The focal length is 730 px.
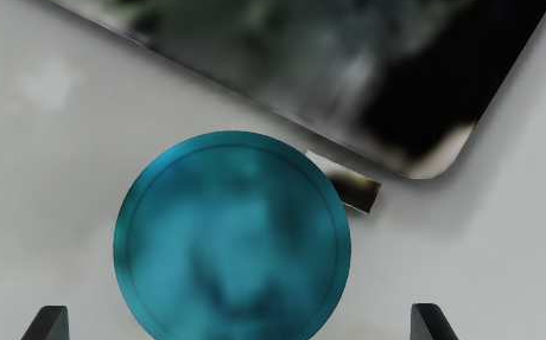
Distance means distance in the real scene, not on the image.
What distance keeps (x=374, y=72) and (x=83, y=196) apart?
4.99 inches

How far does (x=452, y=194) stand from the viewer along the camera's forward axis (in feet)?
0.98

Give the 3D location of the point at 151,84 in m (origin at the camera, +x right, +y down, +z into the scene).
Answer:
(-0.050, -0.035, 0.295)

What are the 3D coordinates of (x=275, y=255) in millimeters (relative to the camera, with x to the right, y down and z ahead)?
(1, 26, 219)

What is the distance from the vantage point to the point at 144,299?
217mm

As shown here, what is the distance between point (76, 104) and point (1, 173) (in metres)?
0.04

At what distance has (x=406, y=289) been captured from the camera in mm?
298

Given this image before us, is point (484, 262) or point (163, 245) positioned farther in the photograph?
point (484, 262)

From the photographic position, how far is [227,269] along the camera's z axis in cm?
21.8

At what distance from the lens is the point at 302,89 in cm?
28.9

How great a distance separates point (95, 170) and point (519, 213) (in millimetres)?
174

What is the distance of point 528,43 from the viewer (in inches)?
11.90

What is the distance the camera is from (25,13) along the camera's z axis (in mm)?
294

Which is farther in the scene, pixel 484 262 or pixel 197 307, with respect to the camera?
pixel 484 262

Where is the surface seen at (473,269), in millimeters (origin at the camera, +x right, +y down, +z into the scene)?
(82, 41, 299)

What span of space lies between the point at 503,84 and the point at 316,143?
8.1cm

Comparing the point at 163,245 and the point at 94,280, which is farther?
the point at 94,280

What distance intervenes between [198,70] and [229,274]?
10.1 centimetres

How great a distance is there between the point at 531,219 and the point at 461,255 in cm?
3.2

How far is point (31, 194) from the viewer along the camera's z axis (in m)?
0.29

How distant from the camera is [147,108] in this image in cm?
29.5
